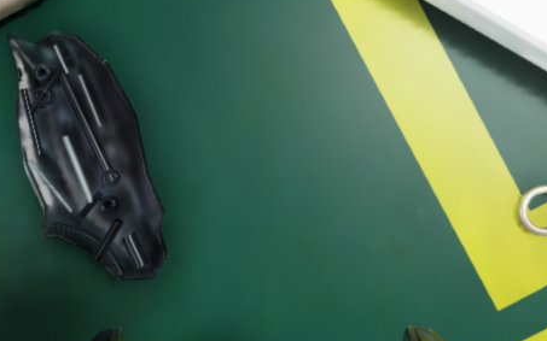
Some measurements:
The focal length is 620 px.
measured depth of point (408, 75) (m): 0.176
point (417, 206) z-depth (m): 0.177
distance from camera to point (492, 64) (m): 0.176
